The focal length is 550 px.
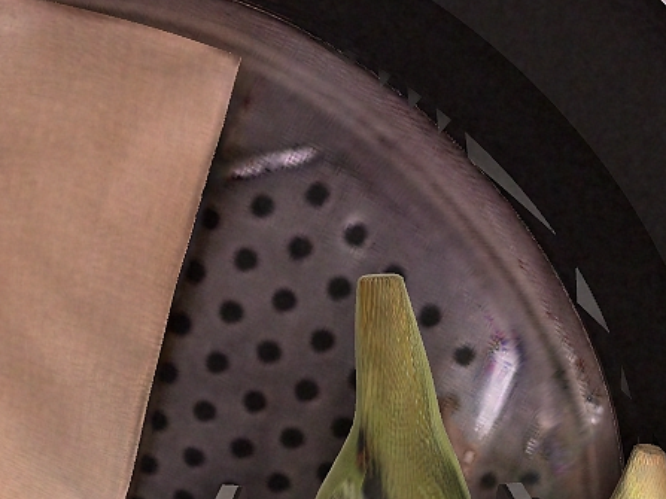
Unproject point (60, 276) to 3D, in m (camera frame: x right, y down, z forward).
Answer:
(-0.086, 0.007, 0.159)

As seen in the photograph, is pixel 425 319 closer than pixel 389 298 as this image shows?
No

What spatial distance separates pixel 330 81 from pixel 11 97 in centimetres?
10.0

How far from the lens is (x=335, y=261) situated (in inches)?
6.55

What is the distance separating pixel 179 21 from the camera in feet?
0.530

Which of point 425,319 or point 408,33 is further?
point 425,319

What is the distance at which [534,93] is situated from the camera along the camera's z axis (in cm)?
12.9

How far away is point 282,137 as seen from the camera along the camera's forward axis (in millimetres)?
165

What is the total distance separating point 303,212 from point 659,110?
0.104 metres

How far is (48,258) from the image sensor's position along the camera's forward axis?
0.520 ft

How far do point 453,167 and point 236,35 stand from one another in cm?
7.9

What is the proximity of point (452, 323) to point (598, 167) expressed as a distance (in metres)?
0.067

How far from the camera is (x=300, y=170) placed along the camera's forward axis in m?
0.165

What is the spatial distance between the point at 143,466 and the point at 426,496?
96 mm

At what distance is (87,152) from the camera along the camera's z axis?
0.153 m

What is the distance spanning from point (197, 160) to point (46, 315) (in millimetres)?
71

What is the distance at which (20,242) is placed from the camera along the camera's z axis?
0.158 meters

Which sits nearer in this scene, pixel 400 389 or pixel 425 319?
pixel 400 389

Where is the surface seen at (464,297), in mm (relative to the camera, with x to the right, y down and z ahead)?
(41, 15, 168)

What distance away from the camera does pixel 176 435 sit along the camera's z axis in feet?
0.546

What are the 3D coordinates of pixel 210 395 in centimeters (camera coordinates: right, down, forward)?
(-3.9, 4.5, 16.6)
